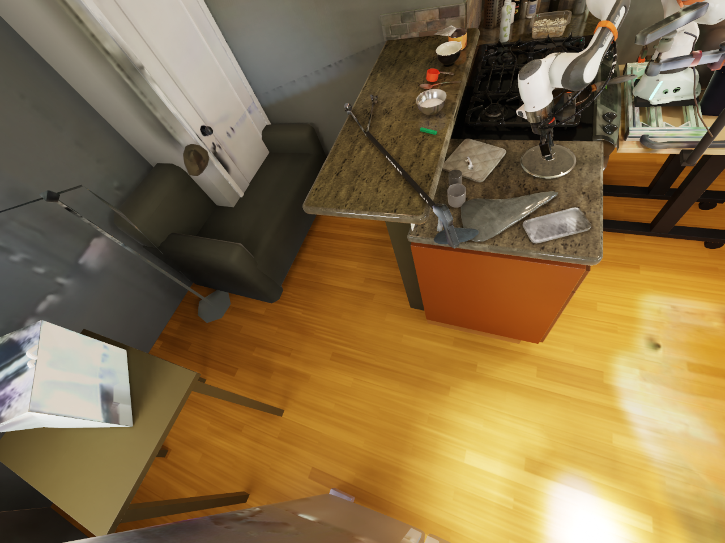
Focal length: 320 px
[request] How far does the camera sit from the glass pan lid at x=567, y=161, in metres?
[reply] The depth is 1.22 m.
[request] Which one is deeper in the image, the beige pot holder at x=491, y=157 or the surface at x=426, y=201?
[reply] The beige pot holder at x=491, y=157, I'd say.
[request] Say which is more distant from the camera: the stovetop grate at x=580, y=40 or the grey cloth at x=496, y=212.
[reply] It's the stovetop grate.
[request] The surface at x=456, y=207 is how far from the camera, in metres?
[reply] About 1.26 m.
[request] Depth reading at the surface at x=597, y=52, in metres?
[reply] 0.94 m.
[request] how far is it the glass pan lid at x=567, y=161 to the stovetop grate at x=580, y=40
I need it in metres.
[reply] I get 0.81 m.
[request] In this picture, how far from the camera is the mixing bowl at x=429, y=106, in metres?
[reply] Roughly 1.31 m.
